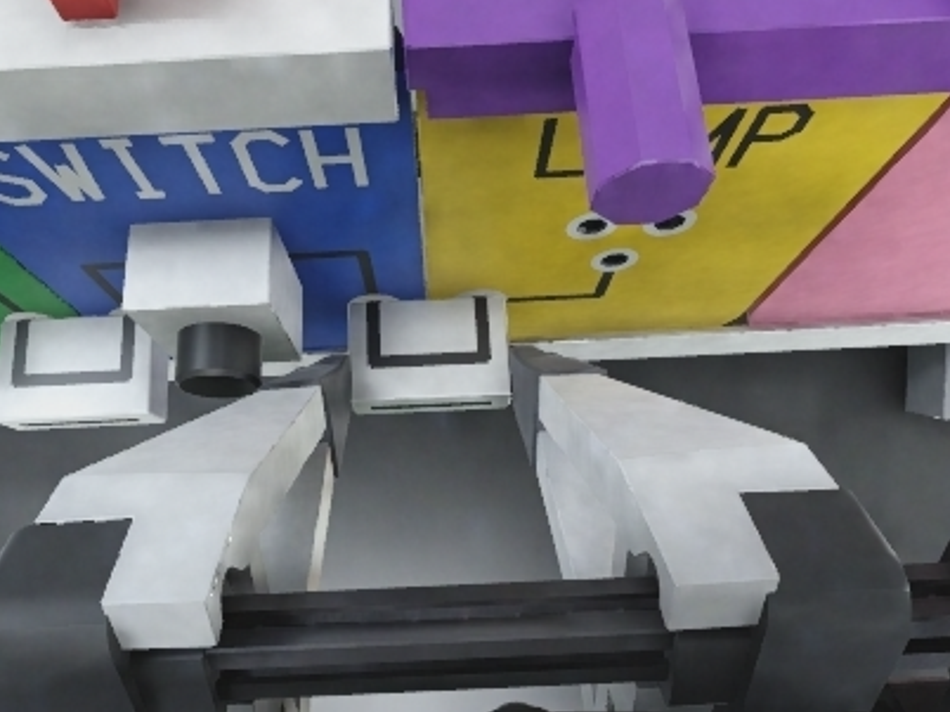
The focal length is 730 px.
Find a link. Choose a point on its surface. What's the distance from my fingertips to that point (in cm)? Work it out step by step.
Where the fingertips would meet: at (429, 361), depth ≈ 16.5 cm
Link: at (450, 337), depth ≈ 16.2 cm
Ahead = object depth − fingertip depth = 16.2 − 16.5 = -0.3 cm
Right of the fingertips ≈ 0.5 cm
Down from the fingertips ≈ -0.5 cm
Distance = √(ahead² + right² + down²) = √((-0.3)² + 0.5² + (-0.5)²) = 0.8 cm
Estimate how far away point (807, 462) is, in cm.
8.9
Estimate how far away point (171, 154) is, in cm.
11.4
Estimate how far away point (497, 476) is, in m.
0.241
